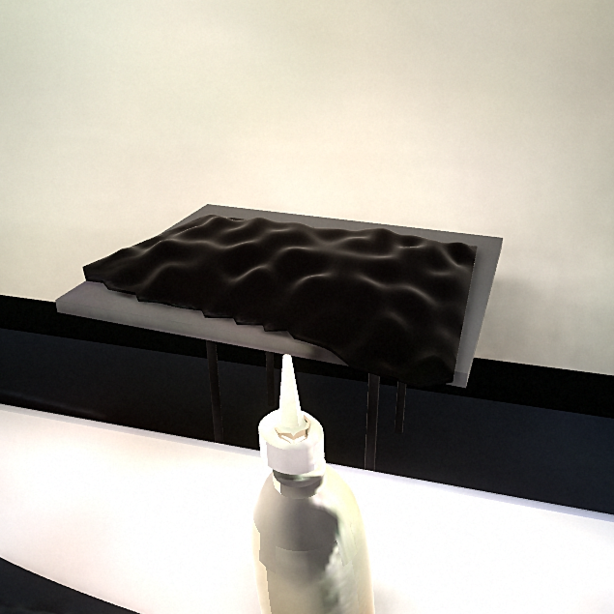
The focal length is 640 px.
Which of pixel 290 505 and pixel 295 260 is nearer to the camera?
pixel 290 505

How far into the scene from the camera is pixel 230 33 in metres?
1.556

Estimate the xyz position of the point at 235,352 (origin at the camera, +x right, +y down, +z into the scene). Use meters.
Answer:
(-0.218, 0.138, 1.965)

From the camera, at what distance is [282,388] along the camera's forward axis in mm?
274

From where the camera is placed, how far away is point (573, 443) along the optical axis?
5.370ft

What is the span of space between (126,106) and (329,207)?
60.4cm

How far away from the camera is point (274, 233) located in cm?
130.8

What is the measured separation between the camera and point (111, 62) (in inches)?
65.75

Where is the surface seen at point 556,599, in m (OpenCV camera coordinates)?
(0.144, 0.168, 0.371)

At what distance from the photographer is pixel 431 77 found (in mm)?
1479

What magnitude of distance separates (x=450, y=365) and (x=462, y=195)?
2.485ft

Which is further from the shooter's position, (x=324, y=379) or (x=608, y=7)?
(x=324, y=379)

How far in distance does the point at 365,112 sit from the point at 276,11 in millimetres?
313

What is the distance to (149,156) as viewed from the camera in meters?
1.761

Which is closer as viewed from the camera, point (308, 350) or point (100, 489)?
point (100, 489)

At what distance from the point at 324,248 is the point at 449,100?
20.45 inches

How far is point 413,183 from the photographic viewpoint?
1.599 metres
